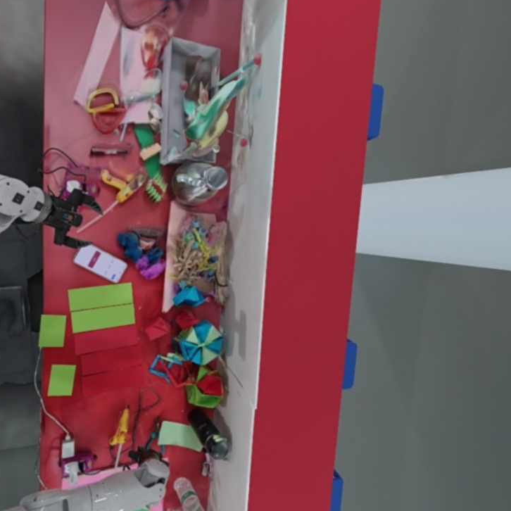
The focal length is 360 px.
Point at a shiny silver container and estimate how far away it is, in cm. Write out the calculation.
Pixel: (200, 172)
Endpoints: (188, 162), (200, 203)
Apparent span = √((200 - 188)² + (203 - 162)²) = 43 px
Actual span ≈ 14.4 cm
Distance from the camera = focal length · actual span / apparent span = 360 · 14.4 / 43 = 120.6 cm
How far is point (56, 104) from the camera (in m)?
1.108
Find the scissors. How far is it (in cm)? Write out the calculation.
Pixel: (110, 108)
Endpoints: (91, 119), (118, 102)
Apparent span = √((118 - 91)² + (119 - 102)²) = 32 px
Actual span ≈ 10.4 cm
Distance from the camera = focal length · actual span / apparent span = 360 · 10.4 / 32 = 117.0 cm
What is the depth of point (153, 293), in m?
1.296
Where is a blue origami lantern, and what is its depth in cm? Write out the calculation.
Pixel: (202, 335)
Endpoints: (179, 356), (218, 331)
Apparent span = √((218 - 179)² + (356 - 331)²) = 46 px
Actual span ≈ 16.9 cm
Distance from the camera = focal length · actual span / apparent span = 360 · 16.9 / 46 = 132.3 cm
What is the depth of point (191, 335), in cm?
126.8
